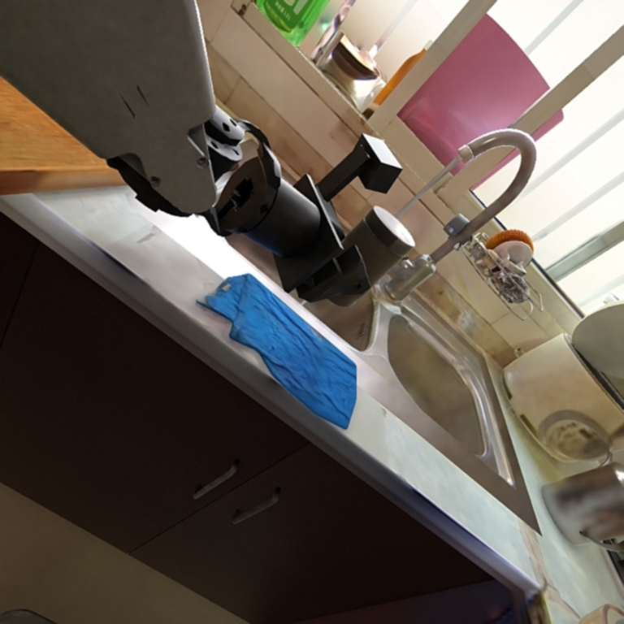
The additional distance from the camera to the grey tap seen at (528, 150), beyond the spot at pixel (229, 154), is 303 millimeters.
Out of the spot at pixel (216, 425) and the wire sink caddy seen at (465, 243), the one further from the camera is the wire sink caddy seen at (465, 243).
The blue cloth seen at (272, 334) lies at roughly 424 millimeters from the camera.
